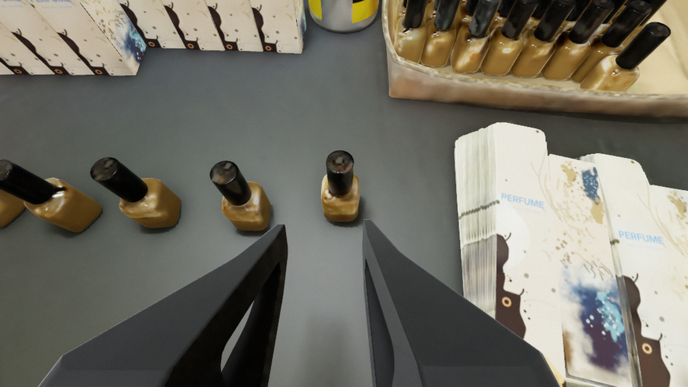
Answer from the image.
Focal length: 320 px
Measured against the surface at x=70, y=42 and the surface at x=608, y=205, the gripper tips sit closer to the surface at x=608, y=205.
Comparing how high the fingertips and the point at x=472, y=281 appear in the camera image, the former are higher.
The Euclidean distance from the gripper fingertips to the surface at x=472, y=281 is 0.12 m.
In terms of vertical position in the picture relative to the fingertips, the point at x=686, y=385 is further down.
